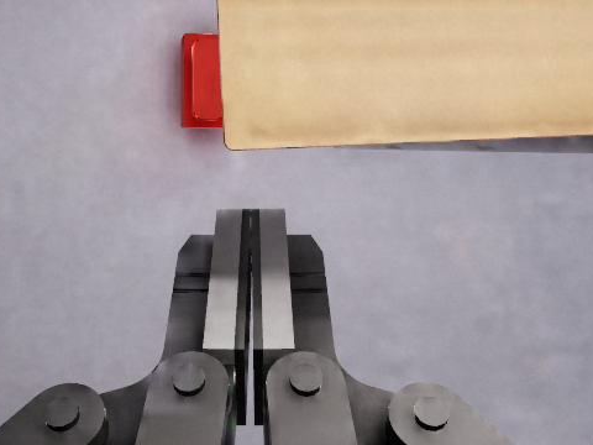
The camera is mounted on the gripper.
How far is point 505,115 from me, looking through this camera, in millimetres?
104
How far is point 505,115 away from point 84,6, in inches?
7.3
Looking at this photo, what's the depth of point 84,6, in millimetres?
245
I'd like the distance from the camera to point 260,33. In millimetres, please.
100
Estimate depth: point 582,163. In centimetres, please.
29.3
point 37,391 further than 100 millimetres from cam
Yes
